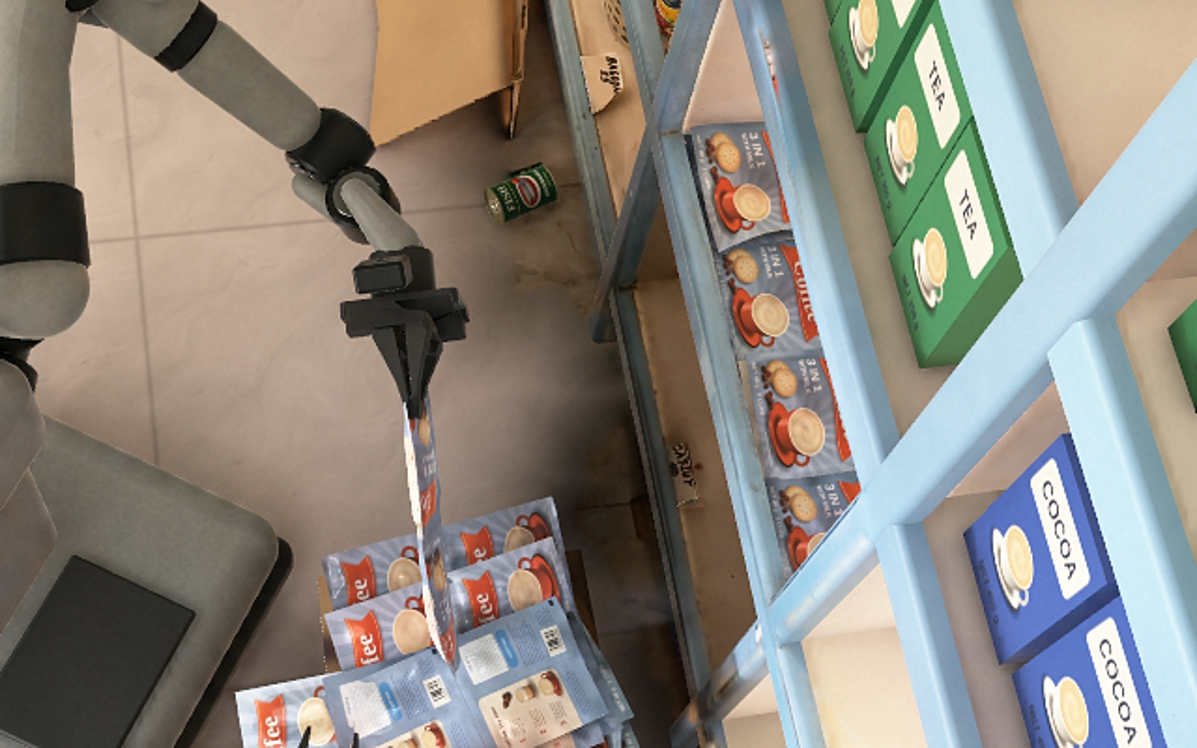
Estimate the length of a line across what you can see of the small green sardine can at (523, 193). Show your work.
Real span ≈ 9.9 cm
Endpoints: (488, 209), (555, 180)
Span in pixels = √((555 - 488)² + (209 - 180)²) = 73 px
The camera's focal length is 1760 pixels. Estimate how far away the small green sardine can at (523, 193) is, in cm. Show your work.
Distance = focal length × real span / span in pixels = 1760 × 9.9 / 73 = 238.7 cm
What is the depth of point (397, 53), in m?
2.424
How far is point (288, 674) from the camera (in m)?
2.082
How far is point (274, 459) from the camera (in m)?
2.189
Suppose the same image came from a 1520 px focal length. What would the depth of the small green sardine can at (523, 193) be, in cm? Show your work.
Distance = focal length × real span / span in pixels = 1520 × 9.9 / 73 = 206.1 cm
